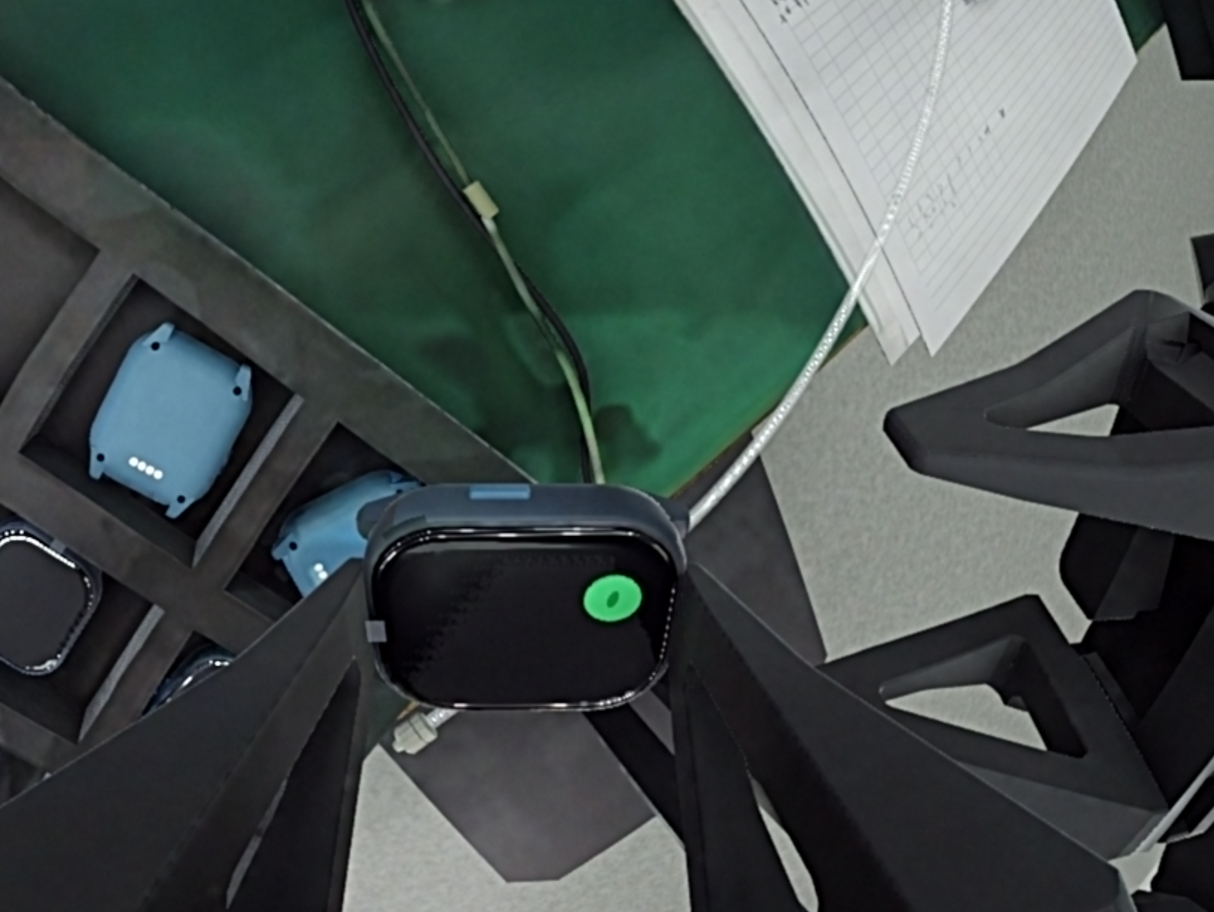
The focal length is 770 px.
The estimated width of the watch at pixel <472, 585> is 4 cm.
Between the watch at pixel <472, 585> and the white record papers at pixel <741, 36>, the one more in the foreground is the watch.
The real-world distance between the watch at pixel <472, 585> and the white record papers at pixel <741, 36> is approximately 24 cm.
